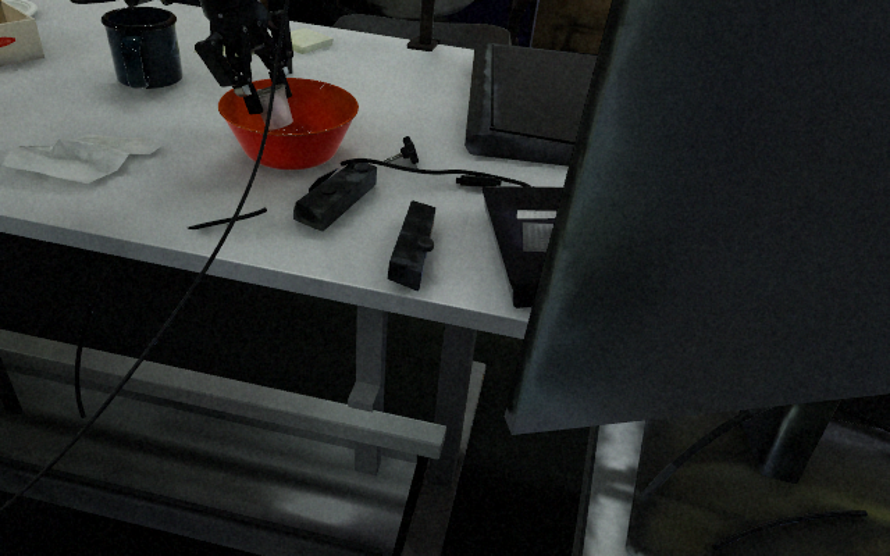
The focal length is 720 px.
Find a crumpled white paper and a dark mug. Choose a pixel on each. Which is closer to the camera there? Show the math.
Crumpled white paper: at (82, 150), depth ≈ 89.2 cm
Dark mug: at (141, 43), depth ≈ 103.6 cm
Compare the depths: 89.2 < 103.6
Answer: crumpled white paper
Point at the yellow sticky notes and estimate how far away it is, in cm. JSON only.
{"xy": [312, 41], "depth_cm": 127.5}
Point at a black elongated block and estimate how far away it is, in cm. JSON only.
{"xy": [333, 191], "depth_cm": 83.4}
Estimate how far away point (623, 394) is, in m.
0.354
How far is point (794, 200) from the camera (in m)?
0.310
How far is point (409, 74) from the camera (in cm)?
122.0
